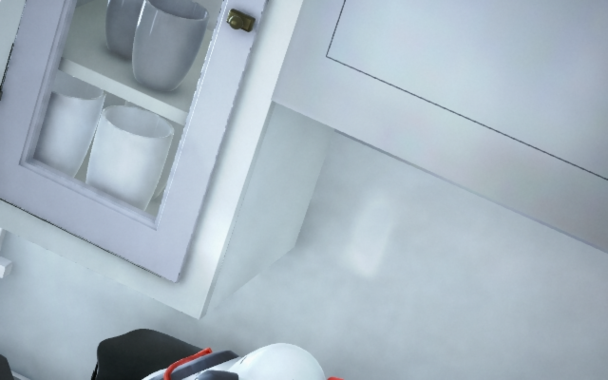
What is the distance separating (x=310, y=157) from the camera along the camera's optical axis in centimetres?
295.0

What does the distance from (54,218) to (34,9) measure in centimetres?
26.7

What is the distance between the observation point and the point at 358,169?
3010 mm

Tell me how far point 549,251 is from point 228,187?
1.559ft

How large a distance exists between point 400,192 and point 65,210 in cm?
46.8

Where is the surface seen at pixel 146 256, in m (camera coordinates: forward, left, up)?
(2.779, 0.195, -0.082)

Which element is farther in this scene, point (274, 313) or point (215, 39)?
point (274, 313)

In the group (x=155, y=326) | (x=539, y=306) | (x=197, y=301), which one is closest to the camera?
(x=197, y=301)

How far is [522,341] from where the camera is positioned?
9.807 feet

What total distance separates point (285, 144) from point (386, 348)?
39.6 cm

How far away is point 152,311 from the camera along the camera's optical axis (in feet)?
10.445

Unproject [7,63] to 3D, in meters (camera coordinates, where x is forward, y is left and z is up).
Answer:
(2.785, 0.368, 0.157)

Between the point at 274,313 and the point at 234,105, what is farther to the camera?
the point at 274,313

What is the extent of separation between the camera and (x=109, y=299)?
3204 mm

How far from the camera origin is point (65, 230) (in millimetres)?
2812

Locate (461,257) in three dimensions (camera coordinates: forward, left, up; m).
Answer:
(2.990, -0.209, -0.090)

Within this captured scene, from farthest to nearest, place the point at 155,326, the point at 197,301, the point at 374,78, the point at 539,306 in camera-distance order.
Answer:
1. the point at 155,326
2. the point at 539,306
3. the point at 197,301
4. the point at 374,78

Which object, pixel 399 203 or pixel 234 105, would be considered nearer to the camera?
pixel 234 105

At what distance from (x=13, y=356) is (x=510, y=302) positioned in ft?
2.527

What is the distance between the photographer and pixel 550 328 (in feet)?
9.742

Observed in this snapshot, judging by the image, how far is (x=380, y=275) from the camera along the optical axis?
3040mm

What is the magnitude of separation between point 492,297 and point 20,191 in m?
0.645

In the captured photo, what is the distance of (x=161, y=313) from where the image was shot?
125.15 inches
